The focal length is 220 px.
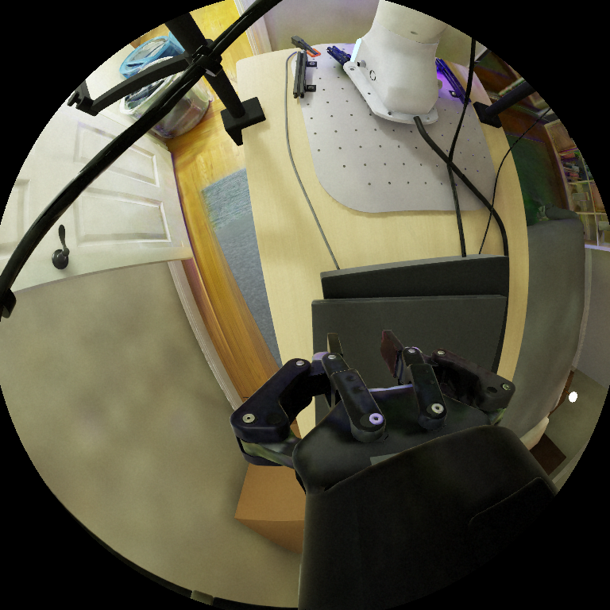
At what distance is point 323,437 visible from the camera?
0.222 ft

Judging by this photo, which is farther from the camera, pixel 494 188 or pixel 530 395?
pixel 530 395

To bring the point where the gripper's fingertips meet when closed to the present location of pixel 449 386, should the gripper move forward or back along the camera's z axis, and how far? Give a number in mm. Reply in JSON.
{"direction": "back", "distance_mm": 58}

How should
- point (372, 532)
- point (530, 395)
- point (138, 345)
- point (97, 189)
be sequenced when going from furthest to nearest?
point (530, 395), point (138, 345), point (97, 189), point (372, 532)

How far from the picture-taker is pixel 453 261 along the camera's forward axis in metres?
0.275

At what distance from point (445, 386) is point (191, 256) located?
4.493 feet

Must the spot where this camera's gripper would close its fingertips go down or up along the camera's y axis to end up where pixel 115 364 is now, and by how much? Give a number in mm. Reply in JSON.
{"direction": "down", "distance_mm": 202}

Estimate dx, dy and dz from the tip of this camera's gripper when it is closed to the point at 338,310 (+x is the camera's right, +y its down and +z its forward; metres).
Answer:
(0.000, -0.022, 0.110)

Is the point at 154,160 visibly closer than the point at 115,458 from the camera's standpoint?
No

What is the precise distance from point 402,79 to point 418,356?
1.356 feet

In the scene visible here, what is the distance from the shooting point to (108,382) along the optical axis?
20.90 inches

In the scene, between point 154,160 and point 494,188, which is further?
point 154,160

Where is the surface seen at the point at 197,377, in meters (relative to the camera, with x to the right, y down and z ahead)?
(-0.621, 0.419, 1.101)

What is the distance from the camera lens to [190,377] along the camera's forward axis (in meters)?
1.039

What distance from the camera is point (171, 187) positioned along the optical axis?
3.413ft

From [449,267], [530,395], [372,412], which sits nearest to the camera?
[372,412]

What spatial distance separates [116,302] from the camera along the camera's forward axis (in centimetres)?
67.6

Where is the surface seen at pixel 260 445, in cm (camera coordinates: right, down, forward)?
(-1.7, 5.4, 7.1)

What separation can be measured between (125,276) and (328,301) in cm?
98.3

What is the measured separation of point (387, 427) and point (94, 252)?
902mm

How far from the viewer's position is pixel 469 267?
0.273m

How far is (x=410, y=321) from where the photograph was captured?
27.6 cm

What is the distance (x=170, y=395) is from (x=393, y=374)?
3.516ft

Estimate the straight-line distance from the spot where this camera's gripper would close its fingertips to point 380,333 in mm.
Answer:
129

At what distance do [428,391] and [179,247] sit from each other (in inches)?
51.04

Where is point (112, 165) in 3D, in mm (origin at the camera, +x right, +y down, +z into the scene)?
(-852, -617, 543)

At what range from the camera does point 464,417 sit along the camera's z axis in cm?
6.3
